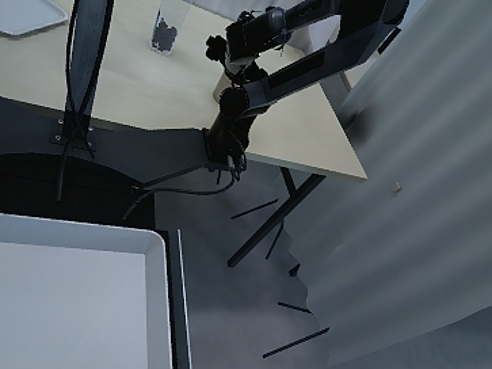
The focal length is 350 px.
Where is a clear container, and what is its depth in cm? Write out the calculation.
Pixel: (161, 38)
Edge pixels: (156, 18), (180, 28)
Size in the image = √((180 - 156)² + (28 - 18)²) = 26 px
Real size ≈ 6.4 cm
Distance = focal length × real size / size in the image = 350 × 6.4 / 26 = 86.2 cm
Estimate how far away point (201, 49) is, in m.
1.08
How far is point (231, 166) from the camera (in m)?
0.72
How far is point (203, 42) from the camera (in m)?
1.12
